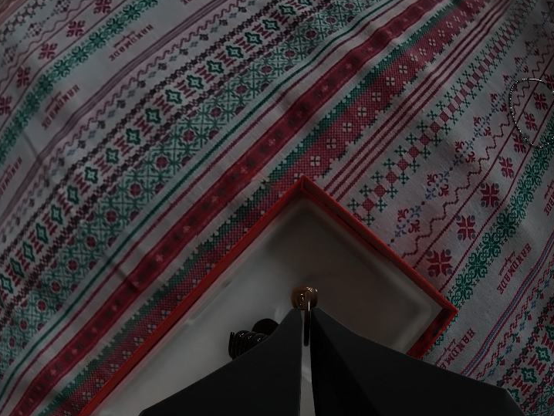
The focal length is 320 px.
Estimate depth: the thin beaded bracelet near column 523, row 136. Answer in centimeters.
Approximately 18.6 centimetres
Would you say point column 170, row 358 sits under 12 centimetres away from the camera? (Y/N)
N
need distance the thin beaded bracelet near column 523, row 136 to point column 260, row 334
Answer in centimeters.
Approximately 22.8 centimetres
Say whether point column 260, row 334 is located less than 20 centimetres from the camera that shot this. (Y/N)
Y
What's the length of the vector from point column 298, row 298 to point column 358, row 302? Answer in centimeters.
Approximately 5.1 centimetres
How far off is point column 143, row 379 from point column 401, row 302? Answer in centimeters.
Approximately 14.2 centimetres
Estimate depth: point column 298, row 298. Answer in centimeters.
Approximately 11.1 centimetres
